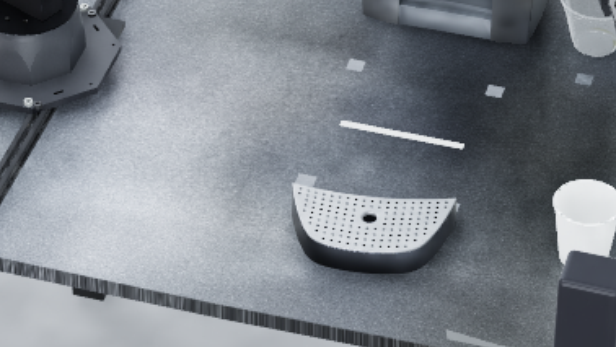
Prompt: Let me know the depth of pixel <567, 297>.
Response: 2.7 m

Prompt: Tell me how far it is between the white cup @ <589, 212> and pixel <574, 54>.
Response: 0.3 m

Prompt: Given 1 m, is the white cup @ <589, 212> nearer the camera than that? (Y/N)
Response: N

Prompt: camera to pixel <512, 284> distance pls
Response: 3.2 m

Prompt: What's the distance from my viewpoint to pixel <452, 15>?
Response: 3.5 m

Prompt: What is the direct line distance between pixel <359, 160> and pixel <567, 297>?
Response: 0.7 m

